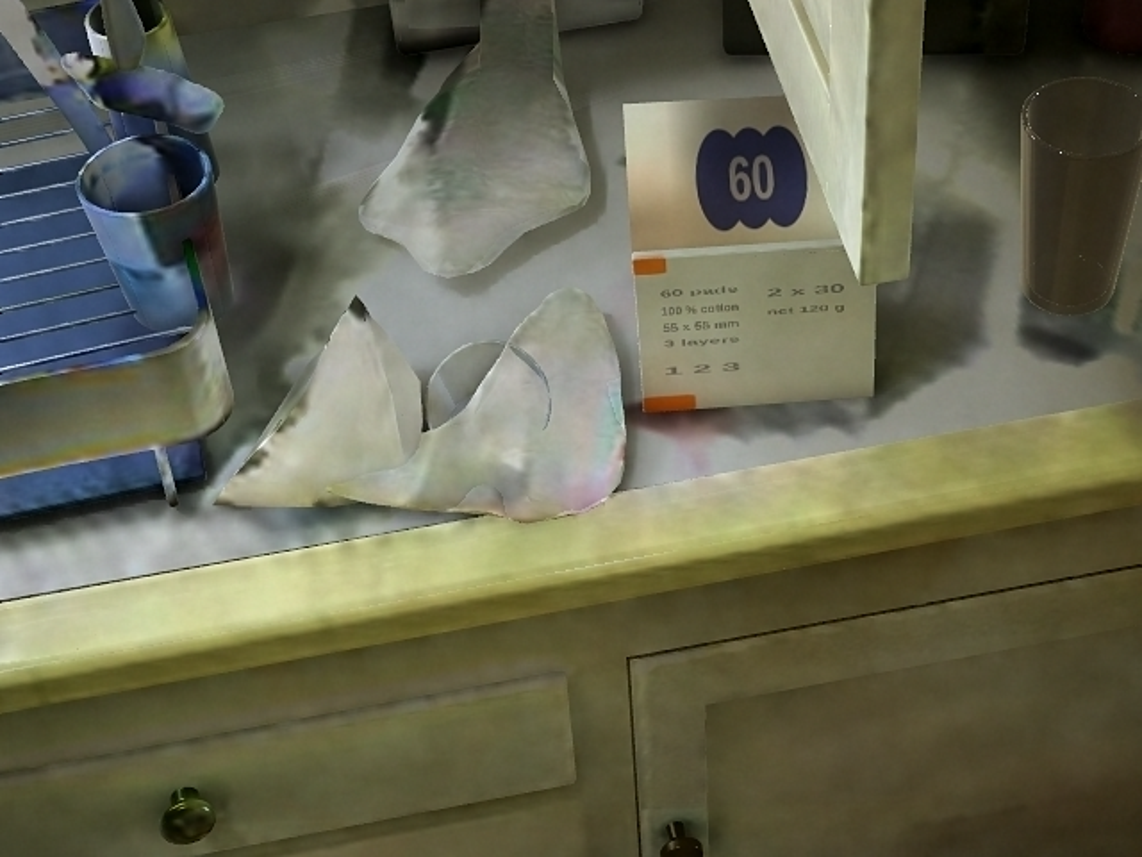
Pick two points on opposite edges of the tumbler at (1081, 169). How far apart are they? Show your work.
Physical span ≈ 13.9 cm
Edges: (1081, 77), (1081, 316)
Span in the image = 316 - 77 = 239 px
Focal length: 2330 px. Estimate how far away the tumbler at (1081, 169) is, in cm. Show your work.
Depth = focal length × physical span / span in the image = 2330 × 13.9 / 239 = 135.5 cm
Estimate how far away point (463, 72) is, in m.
1.512
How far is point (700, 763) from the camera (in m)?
1.431
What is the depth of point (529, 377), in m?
1.318
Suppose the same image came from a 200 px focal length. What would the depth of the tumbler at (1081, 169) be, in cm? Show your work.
Depth = focal length × physical span / span in the image = 200 × 13.9 / 239 = 11.6 cm
